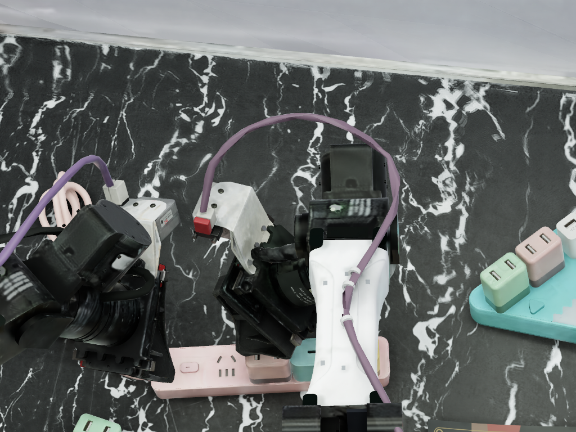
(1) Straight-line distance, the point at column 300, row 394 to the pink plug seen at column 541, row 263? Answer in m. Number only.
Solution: 0.26
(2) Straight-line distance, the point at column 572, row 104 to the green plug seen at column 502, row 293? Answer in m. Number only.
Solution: 0.26
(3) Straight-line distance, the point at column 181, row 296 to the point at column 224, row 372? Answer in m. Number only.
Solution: 0.11
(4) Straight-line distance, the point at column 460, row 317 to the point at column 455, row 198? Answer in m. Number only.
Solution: 0.13
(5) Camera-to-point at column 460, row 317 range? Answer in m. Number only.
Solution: 1.91
